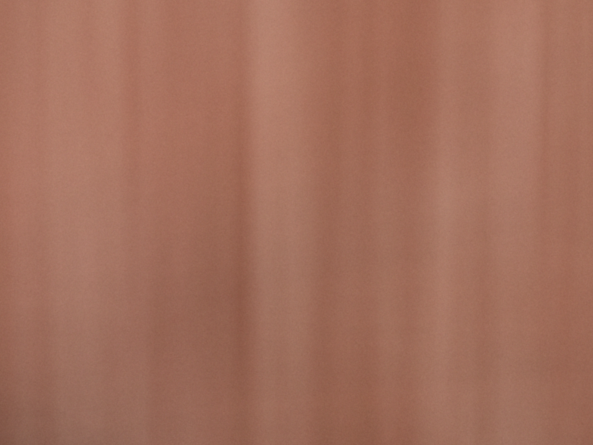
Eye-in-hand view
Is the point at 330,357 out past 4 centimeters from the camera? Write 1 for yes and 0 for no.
1
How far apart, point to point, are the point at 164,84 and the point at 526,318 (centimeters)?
3.5 centimeters
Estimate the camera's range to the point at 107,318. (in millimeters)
92 millimeters
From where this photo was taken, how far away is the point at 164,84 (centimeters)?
9.1 centimeters
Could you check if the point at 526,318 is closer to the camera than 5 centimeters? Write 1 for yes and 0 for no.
0
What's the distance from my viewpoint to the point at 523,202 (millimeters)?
91 millimeters
